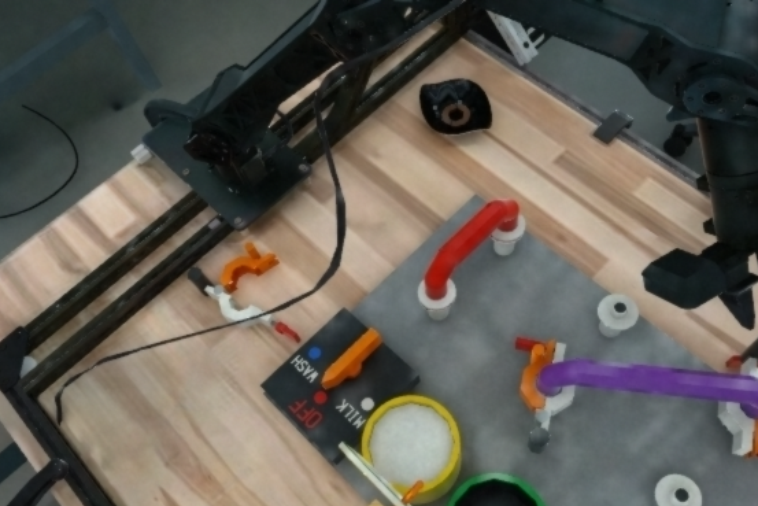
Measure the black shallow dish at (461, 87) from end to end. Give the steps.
Real span: about 8.7 cm
Edges: (422, 112), (489, 101)
Apparent span = sqrt((489 - 422)^2 + (112 - 101)^2) = 68 px
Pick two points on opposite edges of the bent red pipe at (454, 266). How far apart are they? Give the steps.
Real span: about 13.9 cm
Edges: (420, 300), (518, 205)
Apparent span = sqrt((518 - 420)^2 + (300 - 205)^2) = 136 px
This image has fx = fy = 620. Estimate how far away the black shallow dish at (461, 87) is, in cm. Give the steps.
Depth = focal length * real span / apparent span = 620 * 8.7 / 68 = 79.3 cm
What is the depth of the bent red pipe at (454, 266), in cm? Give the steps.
Depth = focal length * real span / apparent span = 620 * 13.9 / 136 = 63.4 cm
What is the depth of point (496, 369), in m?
0.665
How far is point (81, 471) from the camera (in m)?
0.660
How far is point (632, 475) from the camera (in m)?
0.609
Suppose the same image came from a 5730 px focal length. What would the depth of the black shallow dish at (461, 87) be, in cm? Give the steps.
Depth = focal length * real span / apparent span = 5730 * 8.7 / 68 = 733.1 cm
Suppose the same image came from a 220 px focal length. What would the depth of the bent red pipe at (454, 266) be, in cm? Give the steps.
Depth = focal length * real span / apparent span = 220 * 13.9 / 136 = 22.5 cm
